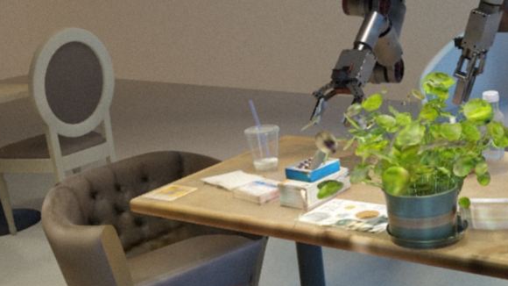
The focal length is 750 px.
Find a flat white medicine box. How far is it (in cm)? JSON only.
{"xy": [271, 194], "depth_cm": 171.3}
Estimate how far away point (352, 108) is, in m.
1.282
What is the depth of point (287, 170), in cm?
167.3
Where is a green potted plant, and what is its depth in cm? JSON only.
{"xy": [413, 209], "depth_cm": 133.7}
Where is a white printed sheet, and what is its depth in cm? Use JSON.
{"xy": [358, 210], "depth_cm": 158.8}
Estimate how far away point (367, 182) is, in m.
1.384
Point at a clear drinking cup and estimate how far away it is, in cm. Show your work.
Location: (264, 144)
Opposite edges: (250, 154), (278, 151)
Size in pixels = sqrt((278 - 250)**2 + (154 - 151)**2) = 28 px
Actual size ~ 7.3 cm
Depth = focal length * actual size / size in pixels = 750 * 7.3 / 28 = 195.5 cm
